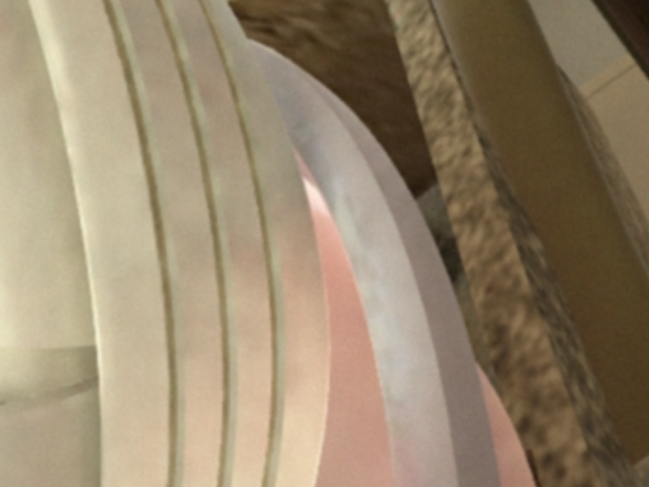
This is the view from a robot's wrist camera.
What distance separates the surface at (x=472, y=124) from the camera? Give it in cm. 23.9
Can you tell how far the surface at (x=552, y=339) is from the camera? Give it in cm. 18.5
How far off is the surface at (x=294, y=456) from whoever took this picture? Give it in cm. 11.4
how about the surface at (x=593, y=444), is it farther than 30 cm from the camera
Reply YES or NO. NO
